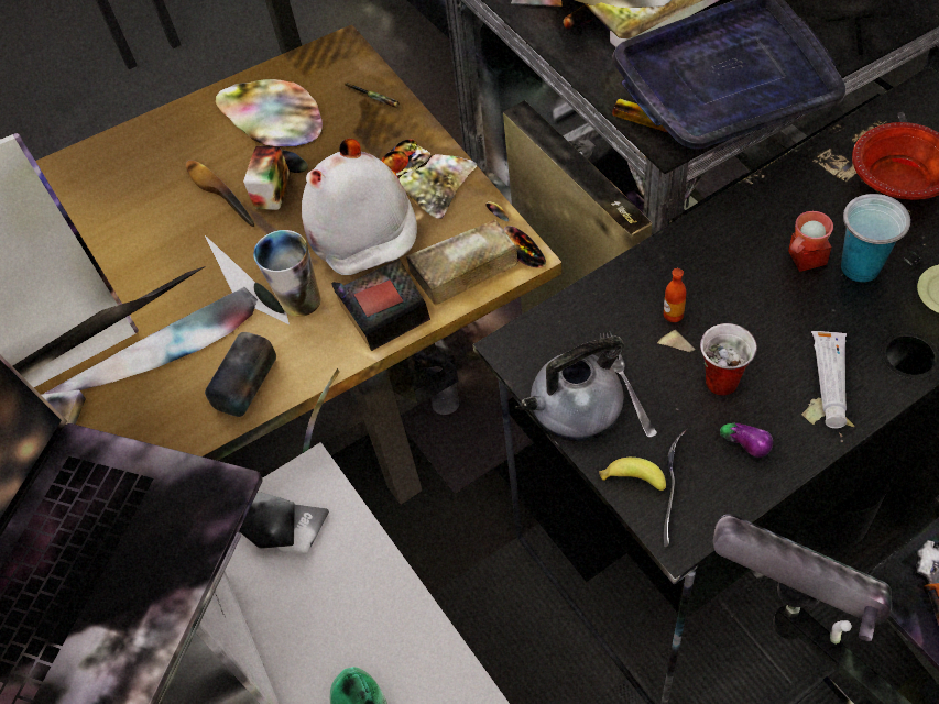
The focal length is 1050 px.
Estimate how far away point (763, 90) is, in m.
1.822
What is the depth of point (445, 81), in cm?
316.8
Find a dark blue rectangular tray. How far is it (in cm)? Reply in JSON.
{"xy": [699, 68], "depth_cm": 183.4}
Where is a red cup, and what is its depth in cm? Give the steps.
Position in the image: (725, 381)
Opposite edges: (700, 343), (745, 369)
Span in the image = sqrt((745 - 700)**2 + (369 - 343)**2) = 52 px
Physical span ~ 7.5 cm
Distance = focal length * physical span / span in the image = 1050 * 7.5 / 52 = 151.4 cm
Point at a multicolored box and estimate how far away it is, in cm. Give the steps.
Position in the image: (265, 171)
Opposite edges: (257, 208), (276, 146)
Span in the image = sqrt((276 - 257)**2 + (208 - 146)**2) = 65 px
Physical span ~ 11.4 cm
Distance = focal length * physical span / span in the image = 1050 * 11.4 / 65 = 184.2 cm
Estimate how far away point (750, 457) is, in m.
1.546
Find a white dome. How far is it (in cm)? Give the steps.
Position in the image: (361, 209)
Opposite edges: (358, 272), (360, 147)
Span in the image = sqrt((360 - 358)**2 + (272 - 147)**2) = 125 px
Physical span ~ 19.8 cm
Distance = focal length * physical span / span in the image = 1050 * 19.8 / 125 = 166.3 cm
